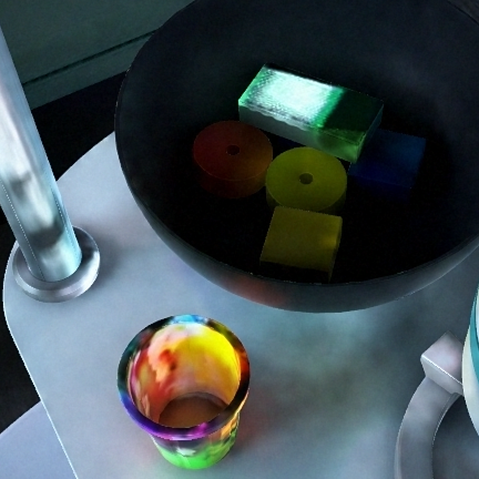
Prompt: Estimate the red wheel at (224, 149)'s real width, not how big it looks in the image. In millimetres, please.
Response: 36

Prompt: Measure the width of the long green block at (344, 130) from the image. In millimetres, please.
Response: 33

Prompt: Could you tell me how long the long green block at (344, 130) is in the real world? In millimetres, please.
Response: 62

